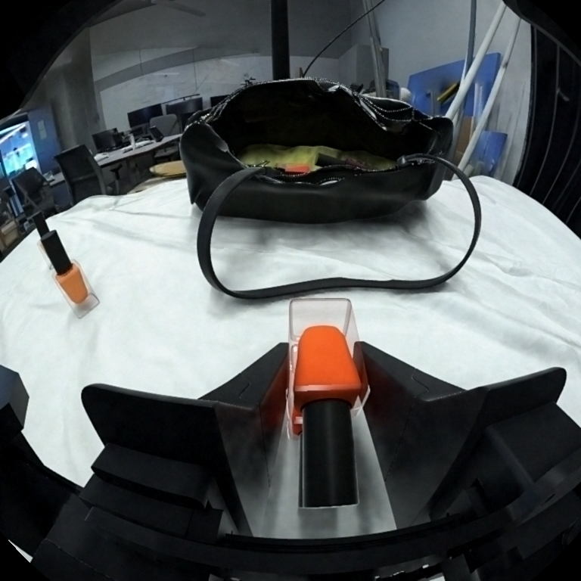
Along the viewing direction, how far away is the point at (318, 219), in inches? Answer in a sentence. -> From the lens, the point at (318, 219) is about 10.9 inches away.
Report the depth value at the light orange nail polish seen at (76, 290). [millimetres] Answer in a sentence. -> The light orange nail polish seen at (76, 290) lies at roughly 169 millimetres from the camera.
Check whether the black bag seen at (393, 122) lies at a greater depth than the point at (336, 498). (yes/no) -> yes
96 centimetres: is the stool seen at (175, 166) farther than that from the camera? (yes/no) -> yes
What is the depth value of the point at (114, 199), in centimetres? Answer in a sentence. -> From the viewpoint of this photo, the point at (114, 199) is 43.1 centimetres away.
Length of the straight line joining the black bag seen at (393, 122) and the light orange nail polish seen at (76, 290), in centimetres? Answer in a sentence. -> As the crow flies, the black bag seen at (393, 122) to the light orange nail polish seen at (76, 290) is 36.0 centimetres.
